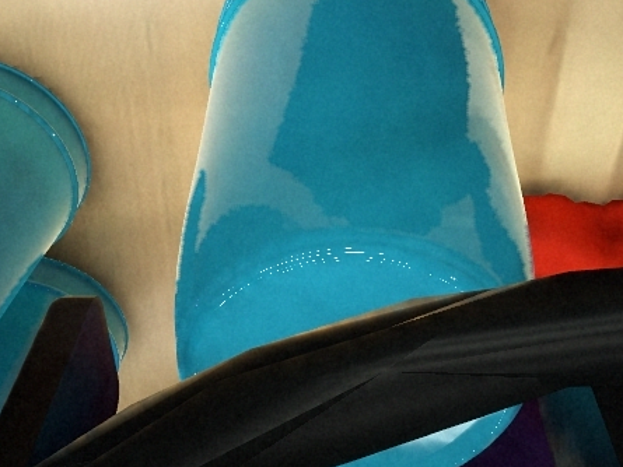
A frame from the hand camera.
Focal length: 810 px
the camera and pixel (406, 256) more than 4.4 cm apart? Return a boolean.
true
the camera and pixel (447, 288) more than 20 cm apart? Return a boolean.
false
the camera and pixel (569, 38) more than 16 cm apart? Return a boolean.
true
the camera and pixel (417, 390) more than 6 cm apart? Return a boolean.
false
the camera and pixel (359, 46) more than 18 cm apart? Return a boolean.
false
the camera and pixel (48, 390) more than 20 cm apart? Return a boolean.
false
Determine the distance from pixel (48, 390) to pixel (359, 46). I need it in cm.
8 cm
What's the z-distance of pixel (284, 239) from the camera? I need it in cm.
10 cm
